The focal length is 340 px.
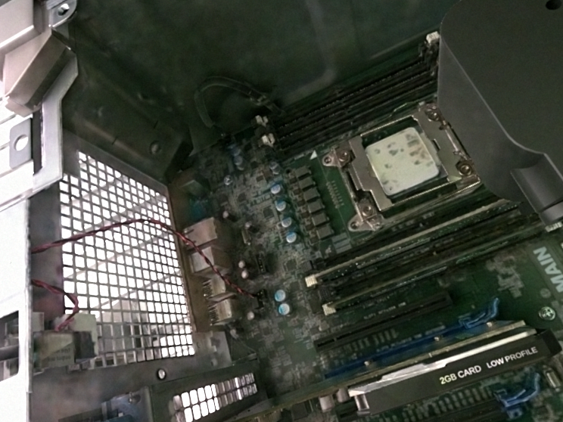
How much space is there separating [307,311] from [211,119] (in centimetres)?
16.5

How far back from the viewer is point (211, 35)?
0.713ft

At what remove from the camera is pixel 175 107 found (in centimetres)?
25.7

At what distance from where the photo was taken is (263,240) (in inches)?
10.30

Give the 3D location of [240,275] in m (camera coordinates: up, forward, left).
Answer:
(-0.048, 0.259, 0.030)

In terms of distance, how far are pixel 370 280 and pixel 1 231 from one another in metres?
0.185

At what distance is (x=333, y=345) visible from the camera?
8.37 inches

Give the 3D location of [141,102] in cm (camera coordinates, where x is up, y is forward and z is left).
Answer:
(6.7, 22.1, 8.6)

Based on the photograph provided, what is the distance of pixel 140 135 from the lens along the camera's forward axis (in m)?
0.227

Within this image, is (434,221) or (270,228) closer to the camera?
(434,221)

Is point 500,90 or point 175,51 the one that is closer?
point 500,90

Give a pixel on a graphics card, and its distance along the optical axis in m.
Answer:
(514, 346), 0.132 m

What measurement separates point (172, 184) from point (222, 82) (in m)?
0.085

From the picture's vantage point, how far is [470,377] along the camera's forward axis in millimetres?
135

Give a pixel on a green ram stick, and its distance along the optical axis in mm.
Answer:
(390, 251), 208 mm

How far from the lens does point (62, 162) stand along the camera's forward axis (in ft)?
0.512

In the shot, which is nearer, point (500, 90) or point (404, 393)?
point (500, 90)

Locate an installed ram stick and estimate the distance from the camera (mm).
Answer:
[500, 241], 181 mm

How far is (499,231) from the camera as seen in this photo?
0.203m

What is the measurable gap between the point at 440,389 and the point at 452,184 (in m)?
0.132

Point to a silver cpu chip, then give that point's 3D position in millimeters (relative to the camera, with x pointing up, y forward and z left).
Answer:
(411,159), at (35, 232, -90)
